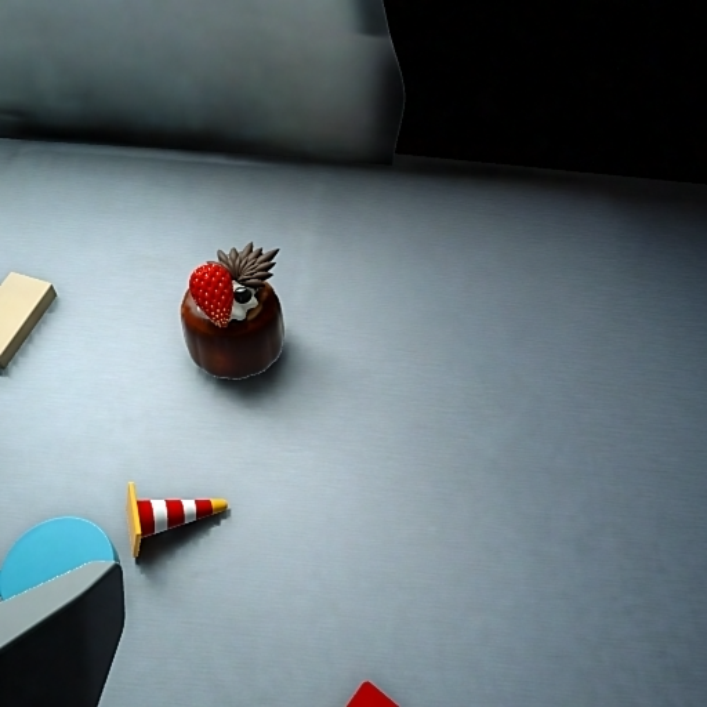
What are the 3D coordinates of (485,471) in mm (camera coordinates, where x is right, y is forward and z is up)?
(71, 387, -63)

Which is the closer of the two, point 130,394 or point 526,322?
point 130,394

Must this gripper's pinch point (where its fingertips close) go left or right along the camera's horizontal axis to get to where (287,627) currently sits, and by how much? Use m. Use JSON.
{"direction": "left", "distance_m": 0.041}

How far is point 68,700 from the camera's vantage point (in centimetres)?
8.5

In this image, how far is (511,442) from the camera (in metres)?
0.40

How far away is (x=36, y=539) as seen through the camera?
340mm

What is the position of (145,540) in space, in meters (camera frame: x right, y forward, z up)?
(-0.103, 0.357, -0.093)

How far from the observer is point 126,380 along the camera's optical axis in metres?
0.41

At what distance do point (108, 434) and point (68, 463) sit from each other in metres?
0.03

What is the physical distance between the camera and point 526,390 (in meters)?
0.42

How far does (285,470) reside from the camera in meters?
0.38

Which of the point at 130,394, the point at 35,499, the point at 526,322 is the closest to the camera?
the point at 35,499

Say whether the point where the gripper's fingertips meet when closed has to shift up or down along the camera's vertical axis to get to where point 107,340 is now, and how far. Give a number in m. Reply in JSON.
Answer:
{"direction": "up", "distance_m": 0.044}

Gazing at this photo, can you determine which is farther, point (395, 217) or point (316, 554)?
point (395, 217)

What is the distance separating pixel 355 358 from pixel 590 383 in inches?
5.45

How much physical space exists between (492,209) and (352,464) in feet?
0.72

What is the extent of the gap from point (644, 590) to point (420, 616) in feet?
0.37

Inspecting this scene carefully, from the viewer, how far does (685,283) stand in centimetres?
46.9

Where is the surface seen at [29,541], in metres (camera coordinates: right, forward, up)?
(-0.153, 0.340, -0.089)

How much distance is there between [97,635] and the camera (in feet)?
0.30

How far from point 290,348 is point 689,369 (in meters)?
0.24

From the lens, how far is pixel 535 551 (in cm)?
36.3

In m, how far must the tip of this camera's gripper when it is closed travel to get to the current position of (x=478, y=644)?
0.26

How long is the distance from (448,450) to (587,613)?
0.346ft

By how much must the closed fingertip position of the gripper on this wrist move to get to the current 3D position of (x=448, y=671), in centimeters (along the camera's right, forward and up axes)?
(3.3, 22.5, -11.0)

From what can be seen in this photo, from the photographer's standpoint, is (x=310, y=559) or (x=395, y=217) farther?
(x=395, y=217)

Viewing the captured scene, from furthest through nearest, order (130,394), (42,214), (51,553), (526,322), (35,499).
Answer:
1. (42,214)
2. (526,322)
3. (130,394)
4. (35,499)
5. (51,553)
